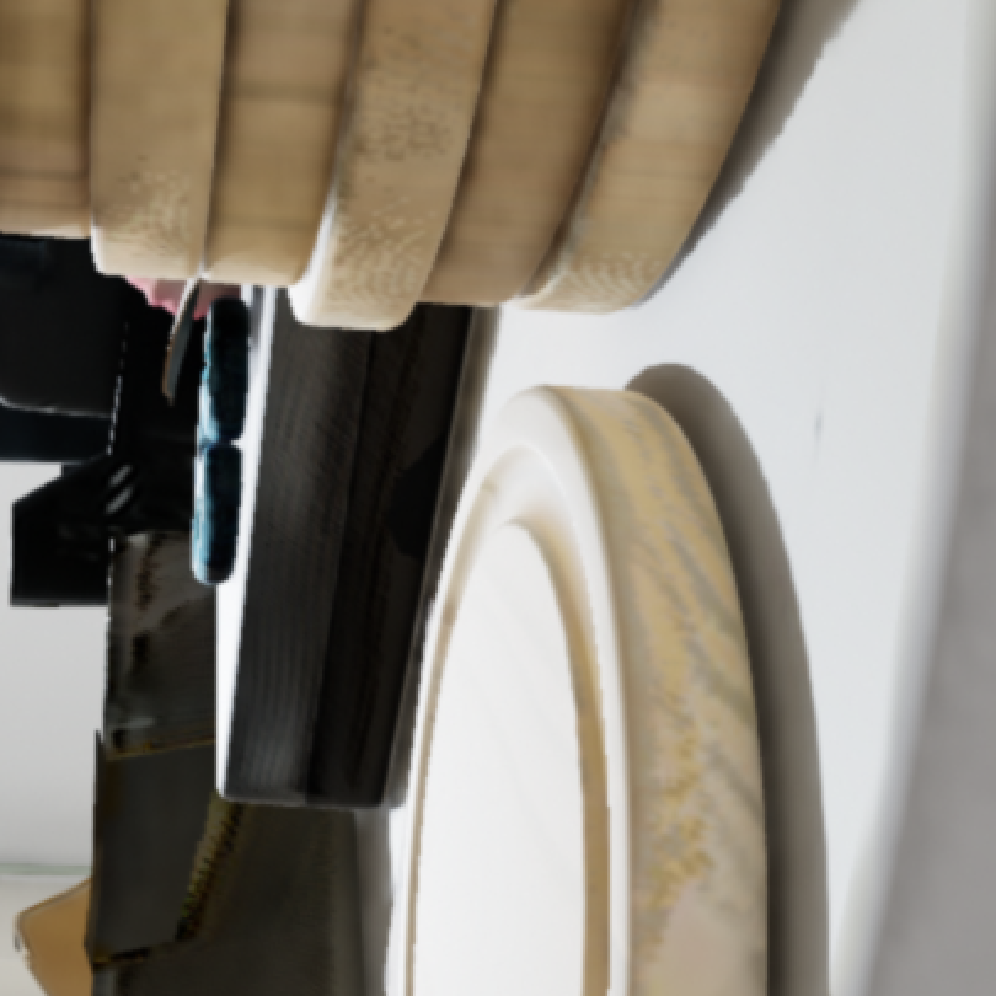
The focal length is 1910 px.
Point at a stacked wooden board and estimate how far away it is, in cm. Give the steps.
Location: (638, 190)
Endpoints: (627, 13), (762, 56)
Size in pixels = √((762 - 627)² + (56 - 13)²) = 142 px
Real size ≈ 2.0 cm
Distance from the camera = focal length · real size / size in pixels = 1910 · 2.0 / 142 = 26.9 cm
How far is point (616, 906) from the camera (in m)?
0.257
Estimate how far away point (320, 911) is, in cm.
67.6
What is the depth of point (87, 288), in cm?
78.5
